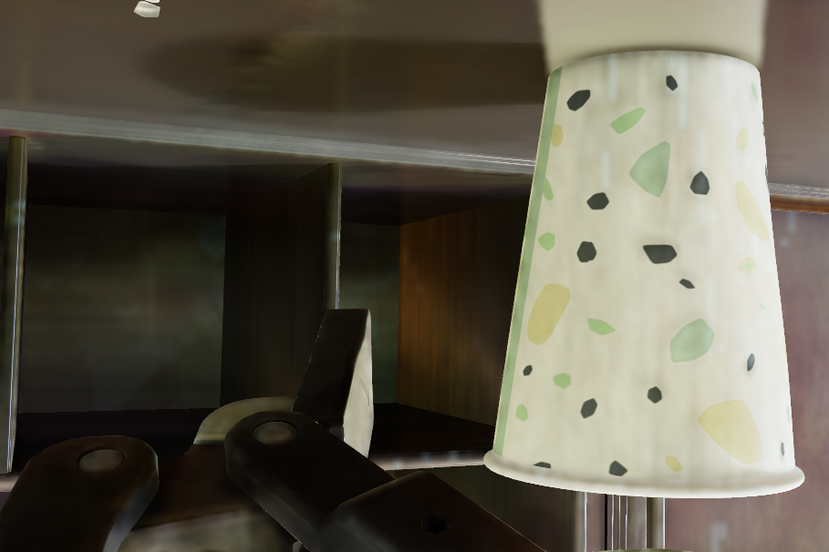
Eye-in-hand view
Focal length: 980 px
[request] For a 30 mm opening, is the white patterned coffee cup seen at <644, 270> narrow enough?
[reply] Nope
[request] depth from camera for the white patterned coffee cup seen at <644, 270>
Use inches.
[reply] 9.5 in
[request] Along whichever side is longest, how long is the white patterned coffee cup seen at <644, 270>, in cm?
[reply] 11.1 cm
